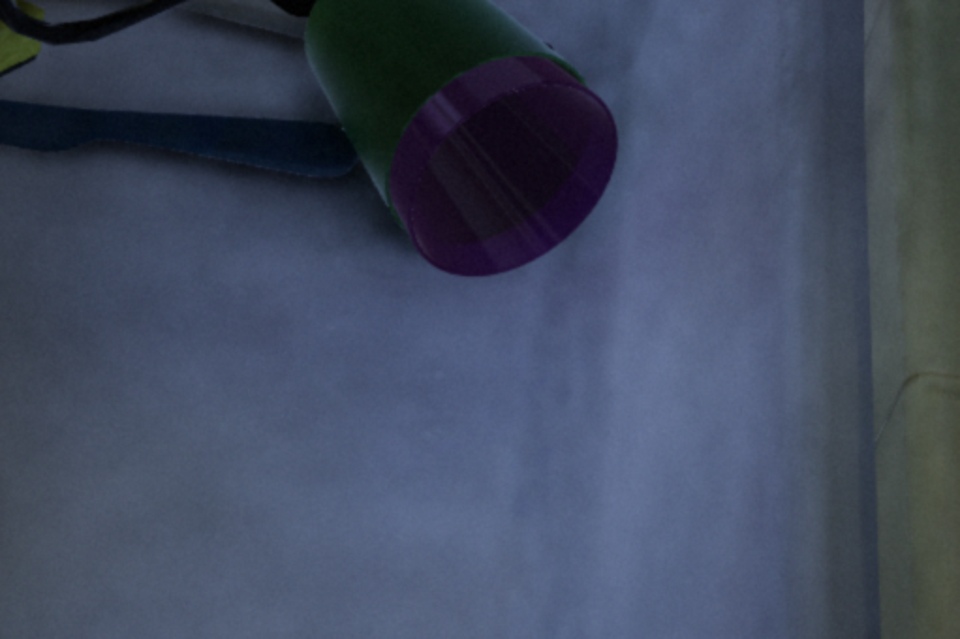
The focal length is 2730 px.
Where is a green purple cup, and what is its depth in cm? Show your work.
Location: (498, 121)
Opposite edges: (417, 249), (582, 84)
Size in the image = √((582 − 417)² + (249 − 84)²) = 233 px
Actual size ≈ 7.6 cm
Distance = focal length × actual size ÷ size in the image = 2730 × 7.6 ÷ 233 = 89.0 cm
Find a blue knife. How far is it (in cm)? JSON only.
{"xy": [2, 119], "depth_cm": 92.0}
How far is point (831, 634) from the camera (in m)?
0.60
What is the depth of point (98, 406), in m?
0.84
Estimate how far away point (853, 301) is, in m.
0.69
